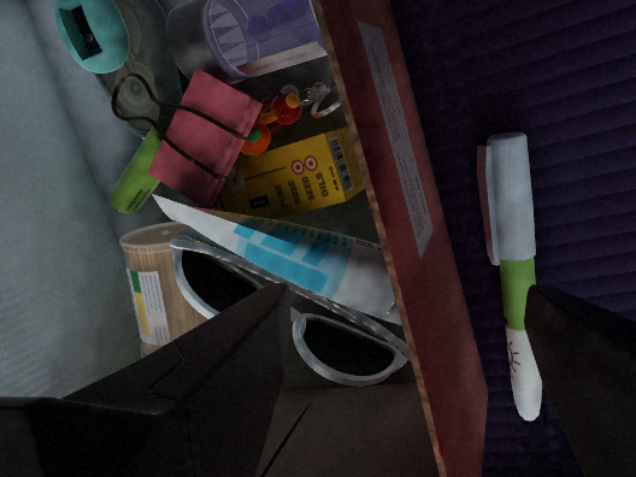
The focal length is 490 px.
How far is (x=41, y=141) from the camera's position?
277 mm

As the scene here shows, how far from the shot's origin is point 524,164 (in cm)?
19.3

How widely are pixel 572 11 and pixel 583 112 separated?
0.040m

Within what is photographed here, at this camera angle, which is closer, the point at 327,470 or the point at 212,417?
the point at 212,417

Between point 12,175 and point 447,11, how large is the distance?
0.742 ft

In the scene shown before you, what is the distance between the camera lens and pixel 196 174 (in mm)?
211

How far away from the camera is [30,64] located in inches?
10.93

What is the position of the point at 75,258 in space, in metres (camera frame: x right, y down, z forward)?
(-0.132, 0.011, 0.284)

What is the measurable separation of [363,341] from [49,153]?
19.8cm

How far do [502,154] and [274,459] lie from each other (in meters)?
0.172

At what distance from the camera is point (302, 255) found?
0.201m

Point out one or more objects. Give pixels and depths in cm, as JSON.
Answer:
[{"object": "teal pencil sharpener", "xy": [106, 33], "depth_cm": 22.8}, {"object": "pink binder clip", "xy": [193, 170], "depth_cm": 21.1}]

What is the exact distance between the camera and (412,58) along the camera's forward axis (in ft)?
0.696

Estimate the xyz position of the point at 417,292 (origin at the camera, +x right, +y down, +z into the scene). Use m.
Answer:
(0.031, 0.016, 0.149)

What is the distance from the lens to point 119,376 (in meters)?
0.066

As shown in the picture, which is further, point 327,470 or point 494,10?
point 327,470

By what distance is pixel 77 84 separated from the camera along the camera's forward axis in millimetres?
285

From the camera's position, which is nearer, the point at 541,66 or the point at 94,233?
the point at 541,66
